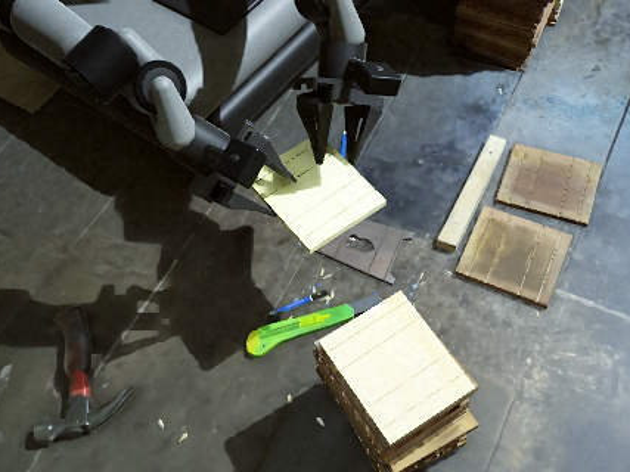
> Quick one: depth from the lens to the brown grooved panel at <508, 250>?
Approximately 102.7 cm
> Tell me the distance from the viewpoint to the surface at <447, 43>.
Approximately 126.0 cm
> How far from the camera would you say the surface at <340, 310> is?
Approximately 99.1 cm
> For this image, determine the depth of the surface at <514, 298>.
Approximately 99.6 cm
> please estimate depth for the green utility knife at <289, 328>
Approximately 98.3 cm
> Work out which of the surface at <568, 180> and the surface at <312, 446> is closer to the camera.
The surface at <312, 446>
